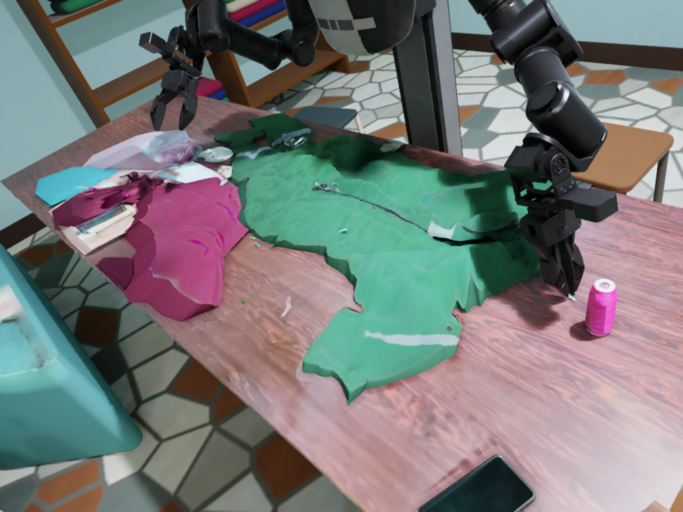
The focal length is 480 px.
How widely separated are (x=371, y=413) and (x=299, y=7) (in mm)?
1074

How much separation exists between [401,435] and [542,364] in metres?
0.262

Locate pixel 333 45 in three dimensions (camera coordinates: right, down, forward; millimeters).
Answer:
(-21, -528, 1214)

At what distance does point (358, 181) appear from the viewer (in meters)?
1.286

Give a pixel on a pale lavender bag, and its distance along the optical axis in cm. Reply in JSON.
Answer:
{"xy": [168, 155], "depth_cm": 165.8}

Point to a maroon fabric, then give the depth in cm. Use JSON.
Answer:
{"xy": [83, 201], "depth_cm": 155.9}

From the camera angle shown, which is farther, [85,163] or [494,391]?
[85,163]

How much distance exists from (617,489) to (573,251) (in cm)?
38.2

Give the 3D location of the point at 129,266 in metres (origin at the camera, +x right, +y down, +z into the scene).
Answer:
(-0.578, 0.028, 1.321)

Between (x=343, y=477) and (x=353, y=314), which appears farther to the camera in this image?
(x=353, y=314)

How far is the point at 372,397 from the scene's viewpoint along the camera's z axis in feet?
2.741

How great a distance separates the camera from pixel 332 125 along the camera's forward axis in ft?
7.368

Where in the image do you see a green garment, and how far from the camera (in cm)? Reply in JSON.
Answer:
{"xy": [407, 236], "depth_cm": 111.3}

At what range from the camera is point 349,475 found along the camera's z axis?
744mm

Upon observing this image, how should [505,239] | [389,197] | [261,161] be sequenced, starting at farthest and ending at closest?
[261,161] → [389,197] → [505,239]

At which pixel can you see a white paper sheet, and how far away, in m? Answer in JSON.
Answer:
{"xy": [199, 172], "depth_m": 1.617}

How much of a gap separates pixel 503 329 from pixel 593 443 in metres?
0.236

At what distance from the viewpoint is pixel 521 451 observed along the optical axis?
708 millimetres

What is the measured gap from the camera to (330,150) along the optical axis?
4.843ft

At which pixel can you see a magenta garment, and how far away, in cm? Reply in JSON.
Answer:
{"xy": [179, 233], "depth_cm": 127.8}

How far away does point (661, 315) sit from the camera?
81.5 centimetres

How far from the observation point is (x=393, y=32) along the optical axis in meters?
1.118
